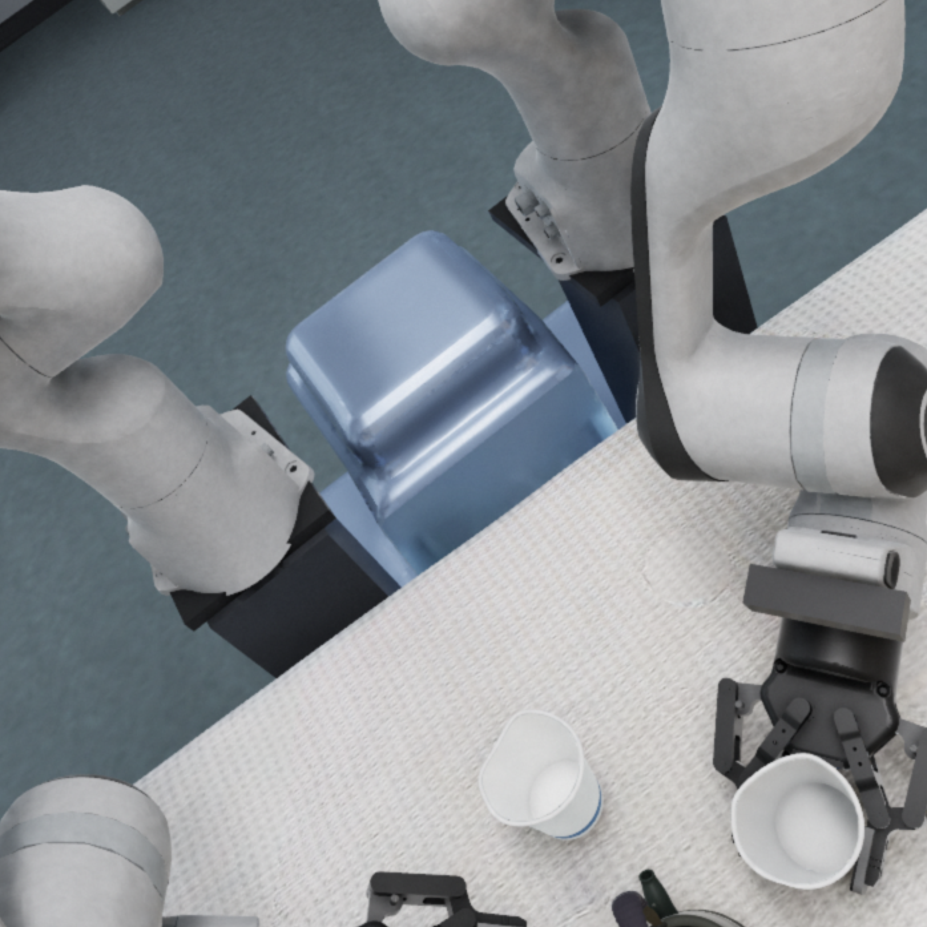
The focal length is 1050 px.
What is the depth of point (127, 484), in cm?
87.4
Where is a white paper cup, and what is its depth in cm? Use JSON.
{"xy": [805, 801], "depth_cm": 68.5}
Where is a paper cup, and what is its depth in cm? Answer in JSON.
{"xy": [559, 781], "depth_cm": 76.6}
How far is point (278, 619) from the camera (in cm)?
103.0
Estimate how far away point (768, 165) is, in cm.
51.6
